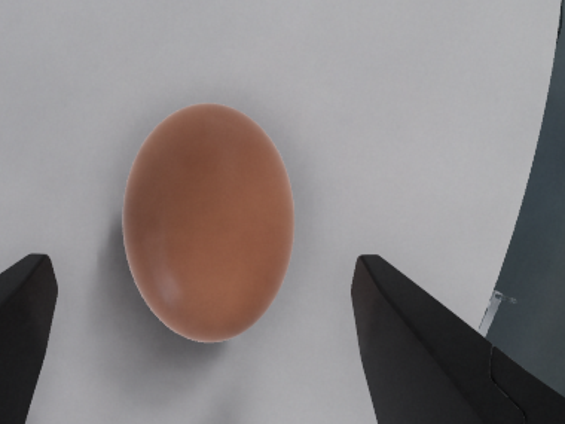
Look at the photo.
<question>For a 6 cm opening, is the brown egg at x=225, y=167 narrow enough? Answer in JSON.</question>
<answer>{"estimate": true}</answer>
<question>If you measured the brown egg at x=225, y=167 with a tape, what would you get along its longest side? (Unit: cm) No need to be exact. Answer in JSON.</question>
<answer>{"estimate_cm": 5}</answer>
